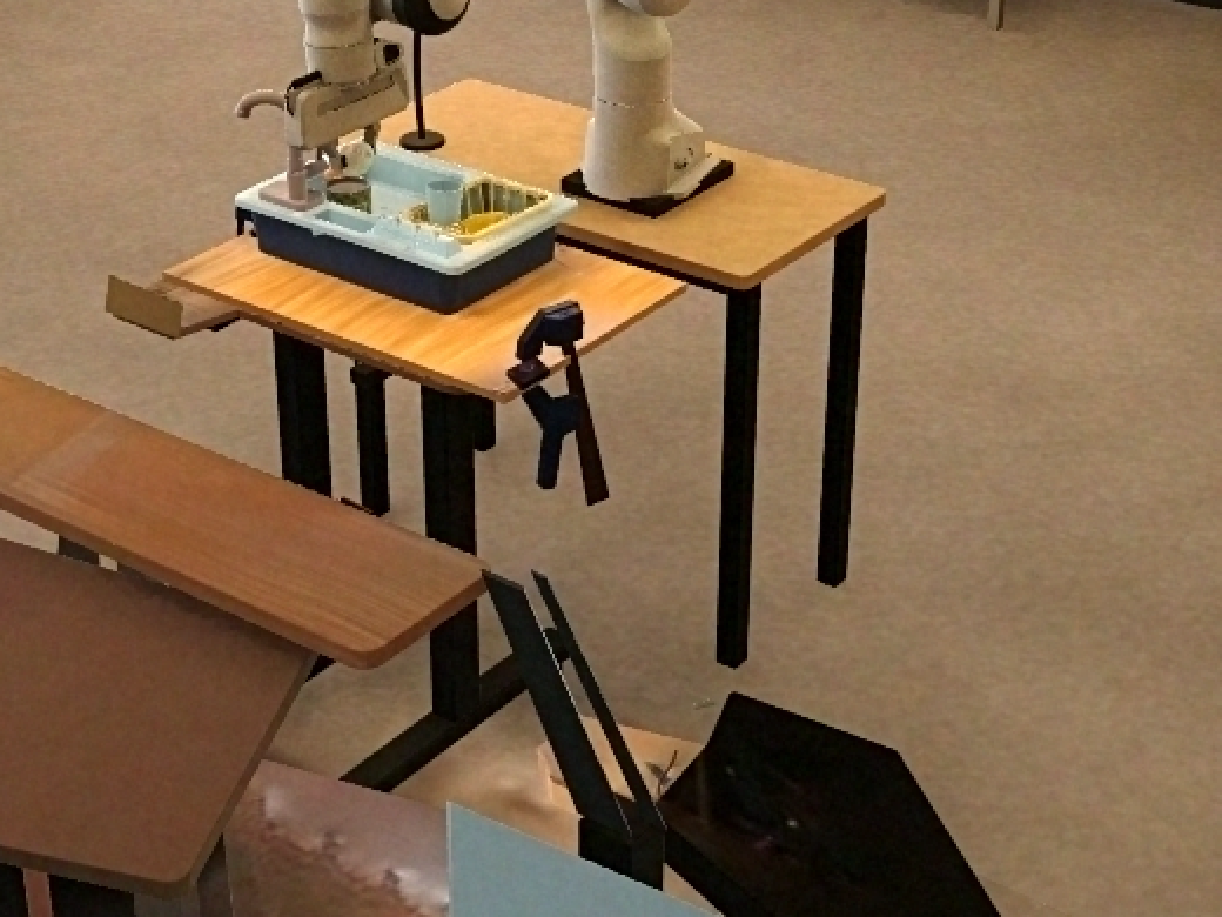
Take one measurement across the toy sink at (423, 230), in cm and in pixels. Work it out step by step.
Real size ≈ 39.6 cm
Opposite edges: (263, 182), (540, 266)
Apparent size = √((540 - 263)² + (266 - 182)²) = 289 px
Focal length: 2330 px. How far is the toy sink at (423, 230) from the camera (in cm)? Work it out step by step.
Depth = focal length · real size / apparent size = 2330 · 39.6 / 289 = 319.3 cm
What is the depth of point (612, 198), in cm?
336.6
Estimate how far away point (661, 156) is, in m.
3.343
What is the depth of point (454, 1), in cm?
290.7
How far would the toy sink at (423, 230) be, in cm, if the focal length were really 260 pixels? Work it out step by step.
Depth = focal length · real size / apparent size = 260 · 39.6 / 289 = 35.6 cm
